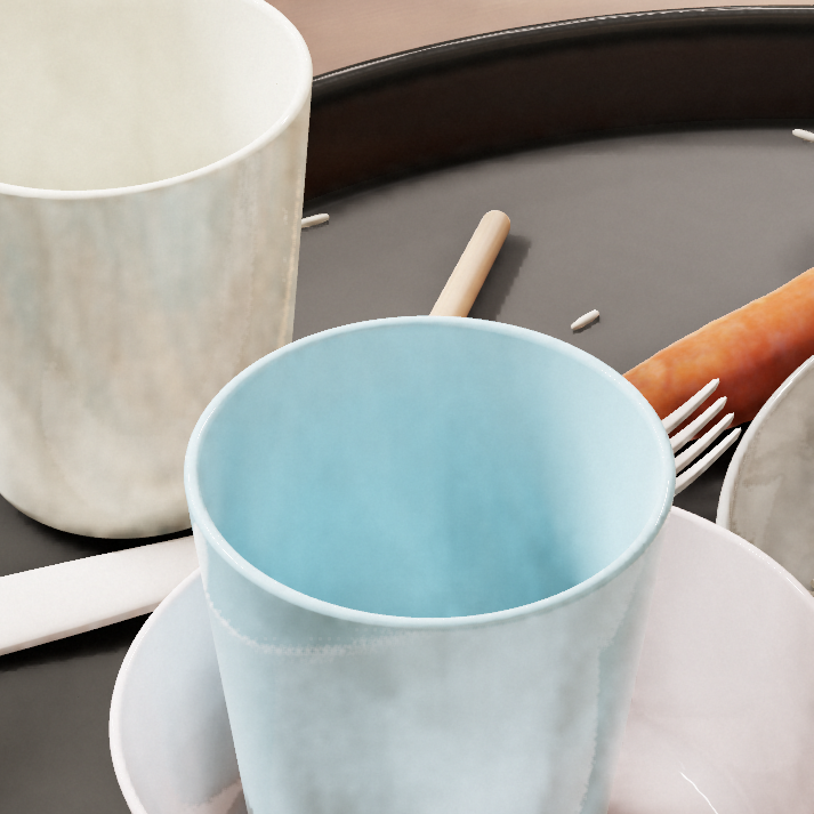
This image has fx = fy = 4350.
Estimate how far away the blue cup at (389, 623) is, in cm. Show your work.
Real span: about 6.9 cm
Endpoints: (203, 585), (636, 675)
Apparent span = sqrt((636 - 203)^2 + (675 - 585)^2) = 442 px
Distance = focal length * real span / apparent span = 4350 * 6.9 / 442 = 67.9 cm
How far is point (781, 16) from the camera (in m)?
0.892
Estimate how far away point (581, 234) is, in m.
0.871
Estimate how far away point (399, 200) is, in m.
0.885
